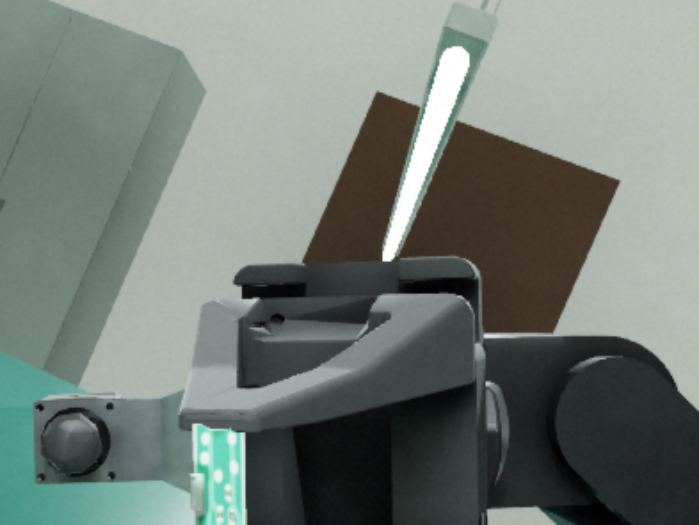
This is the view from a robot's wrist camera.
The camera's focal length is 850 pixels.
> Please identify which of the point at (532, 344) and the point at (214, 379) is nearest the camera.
point at (214, 379)
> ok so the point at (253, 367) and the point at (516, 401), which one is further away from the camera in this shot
point at (516, 401)
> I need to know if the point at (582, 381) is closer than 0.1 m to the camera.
no
